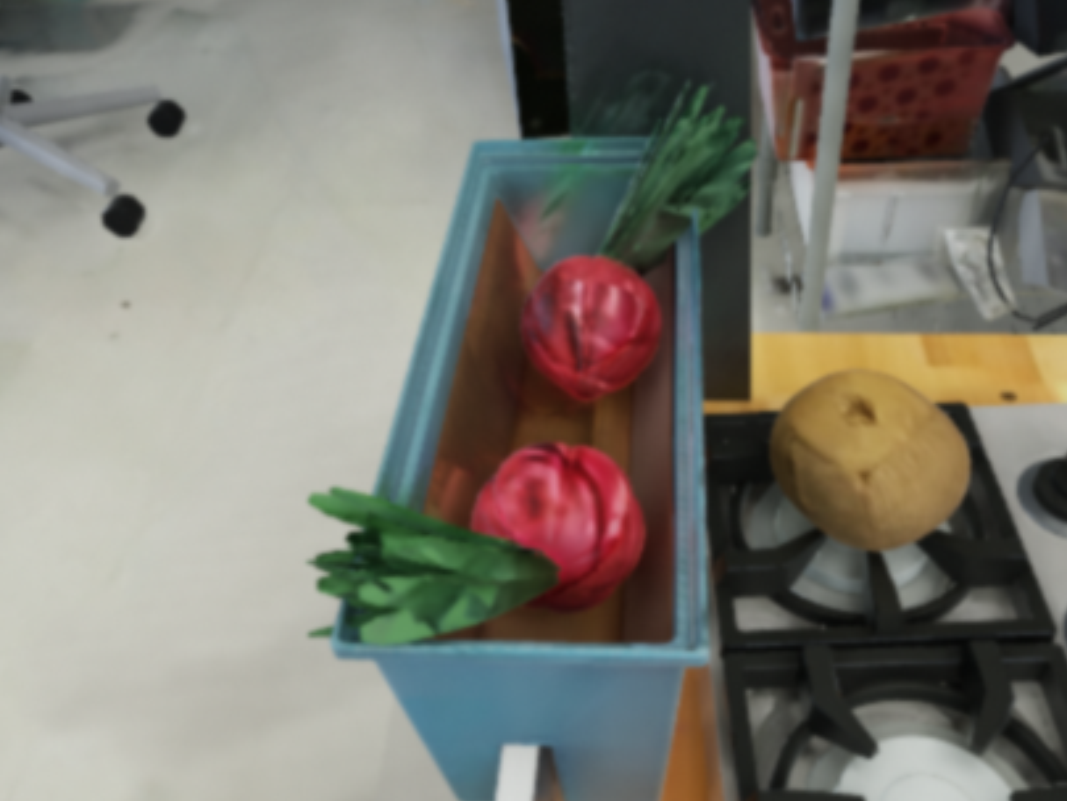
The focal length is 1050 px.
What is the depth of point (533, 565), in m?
0.302
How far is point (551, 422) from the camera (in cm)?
41.9
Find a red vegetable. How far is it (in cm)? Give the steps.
Position in the image: (536, 520)
Endpoints: (316, 568), (642, 513)
Size in pixels = sqrt((642 - 316)**2 + (568 - 513)**2) = 331 px
Actual size ~ 9.9 cm
Depth = focal length * actual size / size in pixels = 1050 * 9.9 / 331 = 31.4 cm
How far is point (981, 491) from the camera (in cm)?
49.3
